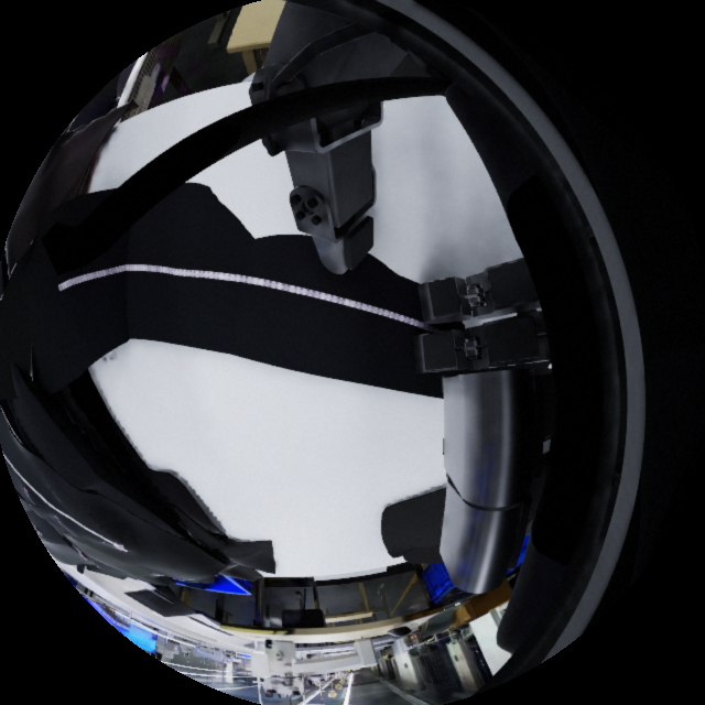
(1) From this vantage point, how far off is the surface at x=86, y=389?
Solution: Roughly 12.6 centimeters
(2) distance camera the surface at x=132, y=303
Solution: Roughly 11.7 centimeters
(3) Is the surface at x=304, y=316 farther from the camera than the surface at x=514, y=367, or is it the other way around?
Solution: The surface at x=514, y=367
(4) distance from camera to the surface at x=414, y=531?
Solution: Roughly 23.8 centimeters
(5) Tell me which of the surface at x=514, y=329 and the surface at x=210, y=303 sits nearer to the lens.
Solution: The surface at x=514, y=329
